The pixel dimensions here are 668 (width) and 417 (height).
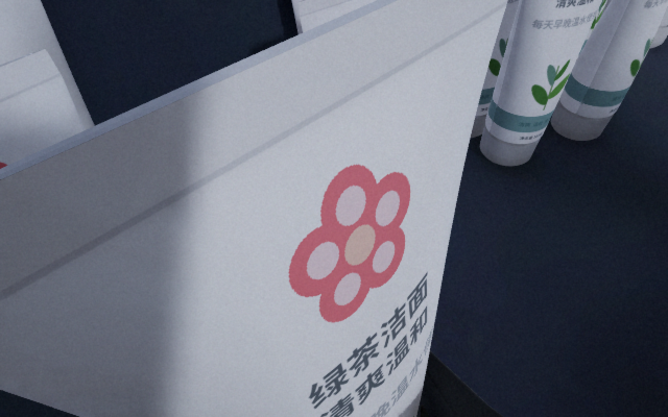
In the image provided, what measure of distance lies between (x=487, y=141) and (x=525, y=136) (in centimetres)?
2.6

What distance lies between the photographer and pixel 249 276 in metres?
0.033

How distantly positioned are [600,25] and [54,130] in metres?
0.291

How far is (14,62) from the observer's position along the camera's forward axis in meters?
0.086

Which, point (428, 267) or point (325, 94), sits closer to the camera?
point (325, 94)

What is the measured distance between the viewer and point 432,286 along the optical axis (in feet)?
0.198

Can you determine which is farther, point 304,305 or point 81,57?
point 81,57

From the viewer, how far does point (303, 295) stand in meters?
0.038

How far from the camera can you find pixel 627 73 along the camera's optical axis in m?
0.255

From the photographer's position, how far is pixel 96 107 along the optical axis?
0.213 m

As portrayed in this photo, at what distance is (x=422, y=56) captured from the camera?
0.127 feet

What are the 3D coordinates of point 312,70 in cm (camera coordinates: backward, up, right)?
(-2.9, 1.0, -0.2)

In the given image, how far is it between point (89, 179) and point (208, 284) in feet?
0.041

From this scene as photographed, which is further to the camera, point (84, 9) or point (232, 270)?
point (84, 9)

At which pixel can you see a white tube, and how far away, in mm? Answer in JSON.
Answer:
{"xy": [518, 131], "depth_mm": 257}

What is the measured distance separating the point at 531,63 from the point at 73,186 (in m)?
0.253

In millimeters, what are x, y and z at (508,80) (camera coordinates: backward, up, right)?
(-240, 76, 105)

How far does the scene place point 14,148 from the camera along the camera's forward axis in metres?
0.092
